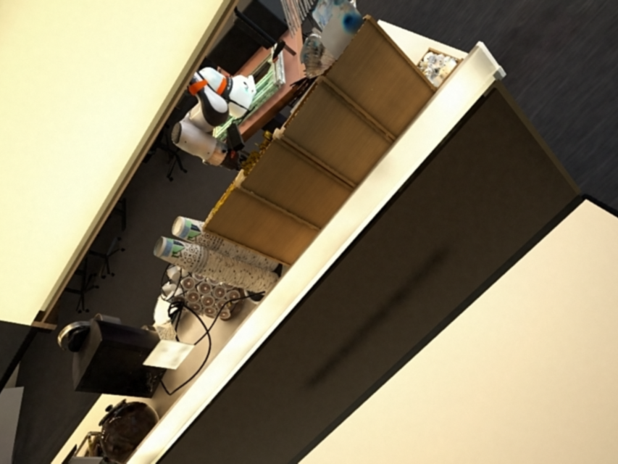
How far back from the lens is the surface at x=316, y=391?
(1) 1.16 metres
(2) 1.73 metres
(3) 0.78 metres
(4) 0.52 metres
(2) 1.73 metres
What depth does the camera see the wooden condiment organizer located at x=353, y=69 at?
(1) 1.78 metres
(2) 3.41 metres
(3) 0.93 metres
(3) 0.93 metres
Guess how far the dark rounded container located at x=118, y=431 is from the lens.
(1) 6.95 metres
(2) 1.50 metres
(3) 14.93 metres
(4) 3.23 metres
(2) 1.50 metres
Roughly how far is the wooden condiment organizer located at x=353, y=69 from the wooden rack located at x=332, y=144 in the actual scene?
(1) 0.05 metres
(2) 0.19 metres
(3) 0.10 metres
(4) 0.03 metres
(2) 0.19 metres
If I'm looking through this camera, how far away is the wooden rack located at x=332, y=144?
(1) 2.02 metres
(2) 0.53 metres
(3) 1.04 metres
(3) 1.04 metres
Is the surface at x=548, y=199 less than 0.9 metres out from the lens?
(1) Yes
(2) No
(2) No
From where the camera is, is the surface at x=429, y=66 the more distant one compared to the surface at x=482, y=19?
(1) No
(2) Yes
(1) No
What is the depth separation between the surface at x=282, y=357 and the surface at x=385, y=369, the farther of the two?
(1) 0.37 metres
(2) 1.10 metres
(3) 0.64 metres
(1) 0.37 metres
